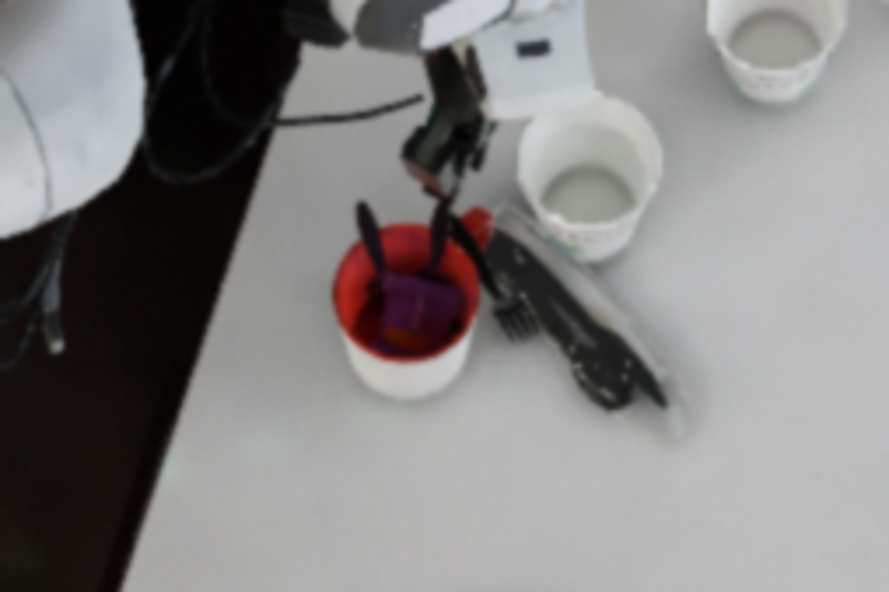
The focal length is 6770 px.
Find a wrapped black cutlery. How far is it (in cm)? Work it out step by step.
Location: (624, 355)
Edges: (557, 350), (619, 300)
Size in pixels = √((619 - 557)² + (350 - 300)²) = 80 px
Real size ≈ 5.0 cm
Depth = focal length × real size / size in pixels = 6770 × 5.0 / 80 = 423.1 cm
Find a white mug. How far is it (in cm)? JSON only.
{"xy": [428, 373], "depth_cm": 411.0}
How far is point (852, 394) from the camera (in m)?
4.19
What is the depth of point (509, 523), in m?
4.15
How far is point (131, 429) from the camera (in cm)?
505.4
